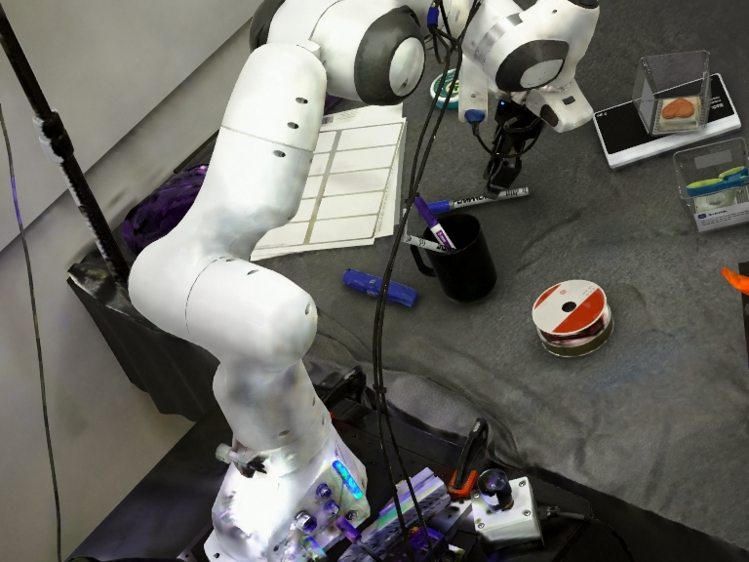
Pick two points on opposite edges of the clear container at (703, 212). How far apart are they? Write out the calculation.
Real span: about 11.8 cm
Opposite edges: (709, 144), (721, 229)
Span in the image = sqrt((721 - 709)^2 + (229 - 144)^2) = 86 px
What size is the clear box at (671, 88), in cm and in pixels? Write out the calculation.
Real span: about 11.7 cm
Opposite edges: (668, 53), (675, 134)
Span in the image = sqrt((675 - 668)^2 + (134 - 53)^2) = 81 px
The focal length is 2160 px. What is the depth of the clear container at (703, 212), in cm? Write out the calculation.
Distance = focal length * real span / span in the image = 2160 * 11.8 / 86 = 296.4 cm
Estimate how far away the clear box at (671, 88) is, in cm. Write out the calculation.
Distance = focal length * real span / span in the image = 2160 * 11.7 / 81 = 312.0 cm
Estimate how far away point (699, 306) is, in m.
2.805
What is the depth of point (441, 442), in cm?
276.8
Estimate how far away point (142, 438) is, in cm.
347.5
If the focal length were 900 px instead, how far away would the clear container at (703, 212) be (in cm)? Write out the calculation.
Distance = focal length * real span / span in the image = 900 * 11.8 / 86 = 123.5 cm
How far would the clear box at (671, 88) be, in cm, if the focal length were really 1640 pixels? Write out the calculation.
Distance = focal length * real span / span in the image = 1640 * 11.7 / 81 = 236.9 cm
